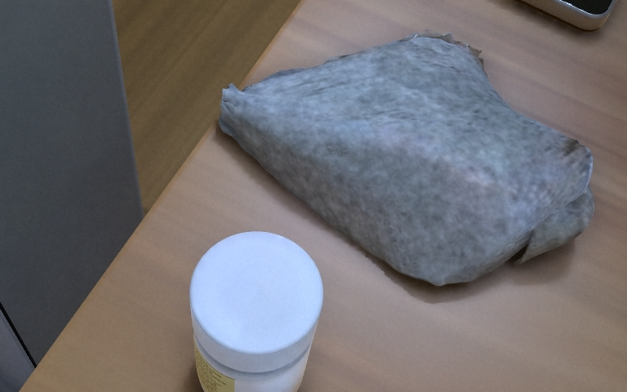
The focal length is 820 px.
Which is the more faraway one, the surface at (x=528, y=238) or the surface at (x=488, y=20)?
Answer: The surface at (x=488, y=20)
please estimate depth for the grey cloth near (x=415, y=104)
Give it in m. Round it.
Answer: 0.33m
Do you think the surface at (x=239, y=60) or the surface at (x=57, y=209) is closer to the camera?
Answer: The surface at (x=57, y=209)
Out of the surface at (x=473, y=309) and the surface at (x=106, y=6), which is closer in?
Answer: The surface at (x=473, y=309)
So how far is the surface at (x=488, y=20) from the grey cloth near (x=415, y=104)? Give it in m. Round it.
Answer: 0.09m
